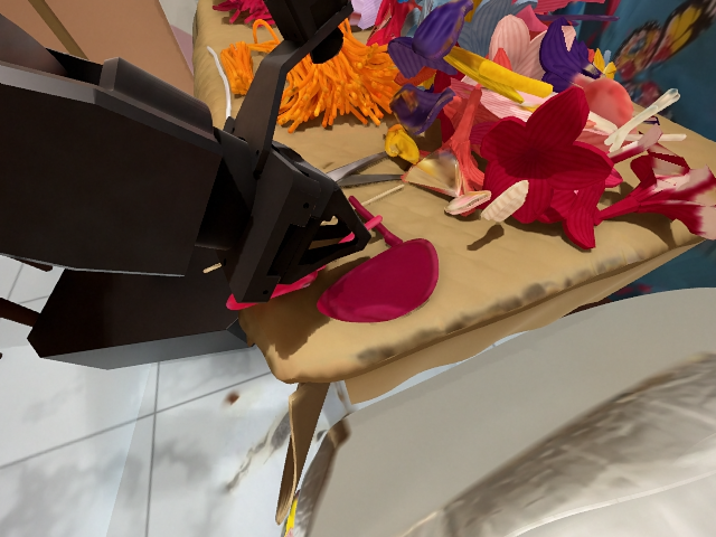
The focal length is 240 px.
I'd like the distance from the camera to the artificial flowers at (542,93).
(a) 0.60 metres
(b) 0.36 metres
(c) 1.01 metres
(d) 0.21 metres
=> d
Along the optical axis, what's the offset from the point at (198,217) to the magenta petal at (396,283)?
(a) 0.11 metres
(b) 0.23 metres
=> a
Tell me the distance from the viewpoint to the point at (515,205).
(a) 1.69 metres
(b) 0.82 metres
(c) 0.40 metres
(d) 0.19 metres
=> d
